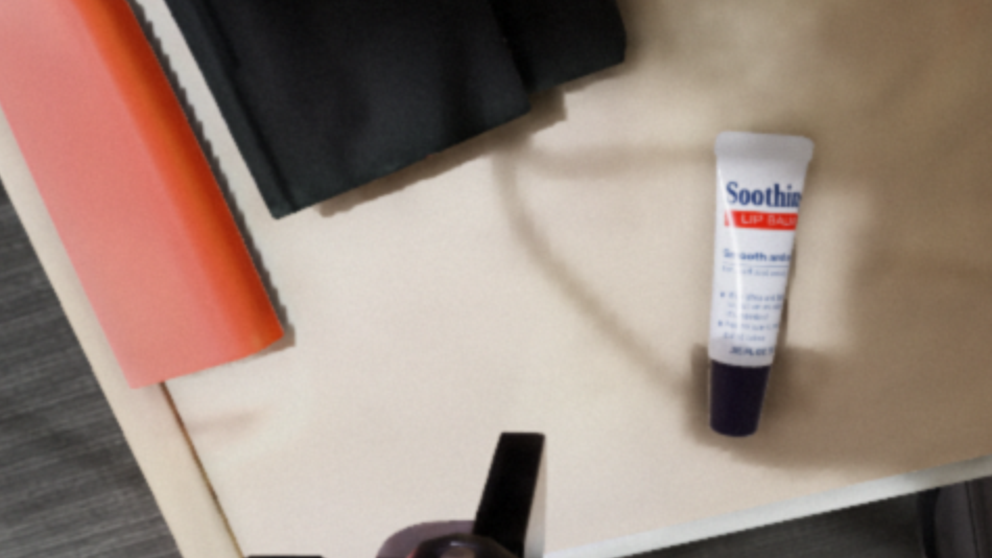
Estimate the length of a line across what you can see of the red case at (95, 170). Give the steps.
Physical span: about 4.3 cm
Endpoints: (40, 196), (189, 127)
Span in the image = sqrt((189 - 40)^2 + (196 - 127)^2) = 164 px
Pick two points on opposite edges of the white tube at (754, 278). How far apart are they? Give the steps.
Physical span: about 6.3 cm
Endpoints: (748, 365), (765, 133)
Span in the image = sqrt((765 - 748)^2 + (365 - 133)^2) = 233 px
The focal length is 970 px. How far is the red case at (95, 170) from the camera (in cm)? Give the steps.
Depth = focal length * physical span / span in the image = 970 * 4.3 / 164 = 25.4 cm
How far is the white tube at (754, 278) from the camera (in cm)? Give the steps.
Depth = focal length * physical span / span in the image = 970 * 6.3 / 233 = 26.2 cm
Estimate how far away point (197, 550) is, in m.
0.31
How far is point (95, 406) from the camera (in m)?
1.06
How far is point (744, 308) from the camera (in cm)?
26.7
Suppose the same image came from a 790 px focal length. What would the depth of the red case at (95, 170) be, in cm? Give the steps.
Depth = focal length * physical span / span in the image = 790 * 4.3 / 164 = 20.7 cm
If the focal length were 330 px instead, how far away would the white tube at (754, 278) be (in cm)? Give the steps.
Depth = focal length * physical span / span in the image = 330 * 6.3 / 233 = 8.9 cm
